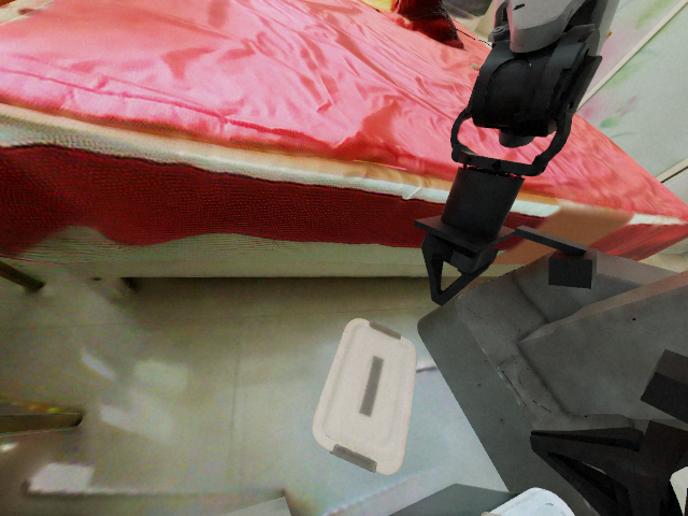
For the small white lidded box at (343, 454) and the spot at pixel (252, 142), whose distance to the camera is larger?
The small white lidded box at (343, 454).
Camera-wise, the spot at pixel (435, 52) or the spot at pixel (455, 284), which is closer?
The spot at pixel (455, 284).
How much is the distance from the small white lidded box at (343, 454) to the spot at pixel (252, 142)? A rough figure will do.
About 56 cm.
By what amount is the spot at pixel (224, 101) deeper than the spot at pixel (556, 103)? A rough figure will do.
About 18 cm.
What distance separates the spot at pixel (144, 112) from the camera? A rough figure will do.
About 30 cm.
How long would a straight line from the spot at pixel (455, 284) to the spot at pixel (438, 300) be? A rough figure will do.
About 4 cm.
Can you measure the spot at pixel (144, 112) to the spot at pixel (224, 101)? A rough figure will do.
About 10 cm.
Estimate the real-world distance between the spot at pixel (556, 103) and the spot at pixel (435, 52). A rough figure will do.
About 119 cm.
